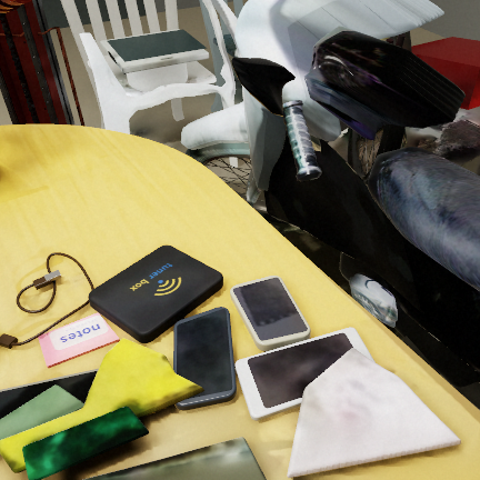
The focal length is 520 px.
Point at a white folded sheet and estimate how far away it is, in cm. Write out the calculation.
Position in the image: (352, 388)
Edges: (352, 347), (374, 461)
Size in pixels = √((374 - 352)² + (461 - 347)²) = 116 px
Physical size ≈ 11.4 cm
Depth = focal length · physical size / size in pixels = 520 · 11.4 / 116 = 51.1 cm
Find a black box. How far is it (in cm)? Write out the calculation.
Position in the image: (138, 288)
Edges: (112, 323), (196, 259)
Size in pixels = √((196 - 112)² + (323 - 259)²) = 106 px
Physical size ≈ 12.7 cm
Depth = focal length · physical size / size in pixels = 520 · 12.7 / 106 = 62.3 cm
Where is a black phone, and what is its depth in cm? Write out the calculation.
Position in the image: (203, 347)
Edges: (173, 361), (233, 356)
Size in pixels = √((233 - 173)² + (361 - 356)²) = 60 px
Physical size ≈ 6.2 cm
Depth = focal length · physical size / size in pixels = 520 · 6.2 / 60 = 53.7 cm
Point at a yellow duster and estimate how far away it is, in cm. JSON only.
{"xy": [157, 379], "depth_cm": 51.9}
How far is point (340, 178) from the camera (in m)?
1.097
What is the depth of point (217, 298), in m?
0.631
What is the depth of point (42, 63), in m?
1.319
